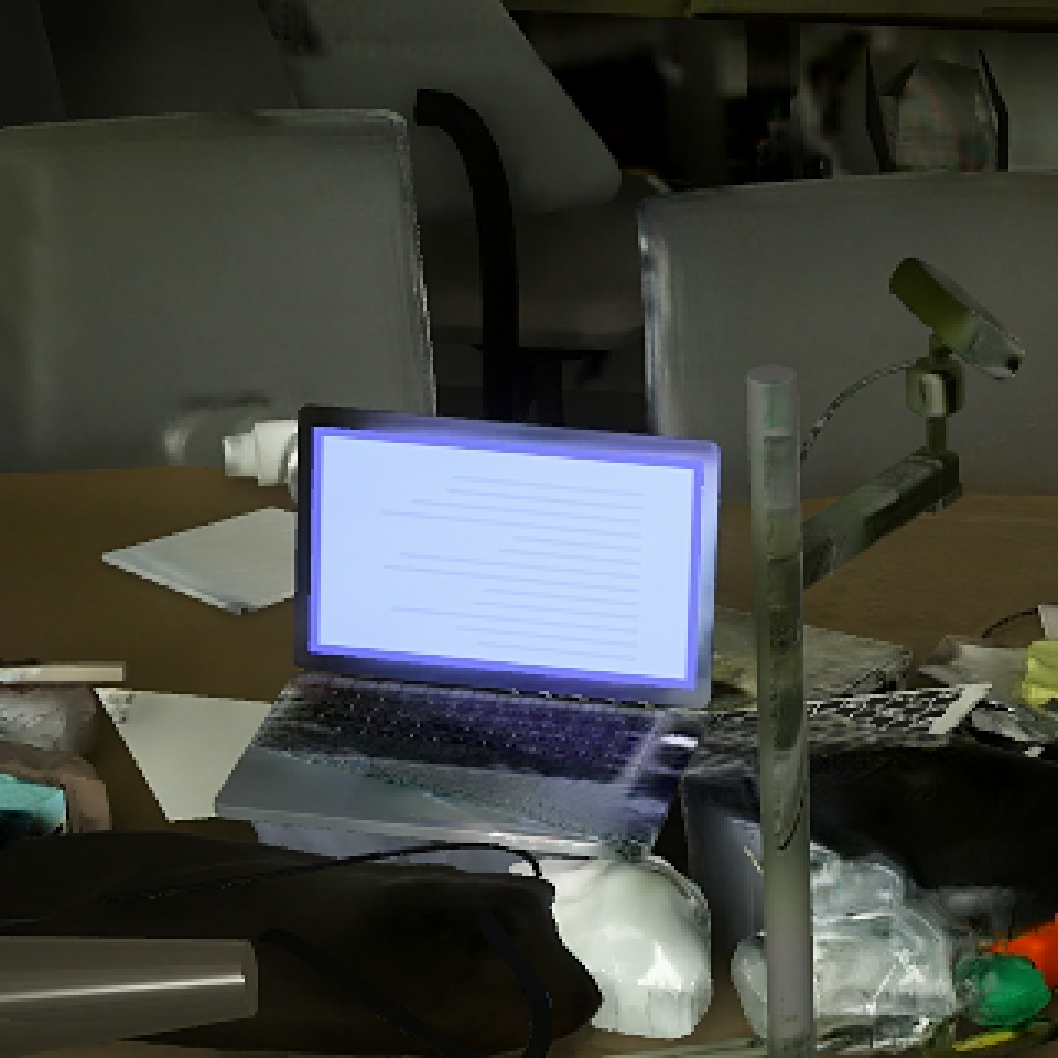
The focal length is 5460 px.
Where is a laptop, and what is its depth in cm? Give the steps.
Location: (474, 540)
Endpoints: (295, 611), (713, 655)
Apparent span = √((713 − 295)² + (655 − 611)²) = 420 px
Actual span ≈ 34.5 cm
Distance from the camera = focal length × actual span / apparent span = 5460 × 34.5 / 420 = 448.5 cm
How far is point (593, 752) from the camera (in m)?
4.293
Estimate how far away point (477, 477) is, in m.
4.345
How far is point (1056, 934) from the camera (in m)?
4.153
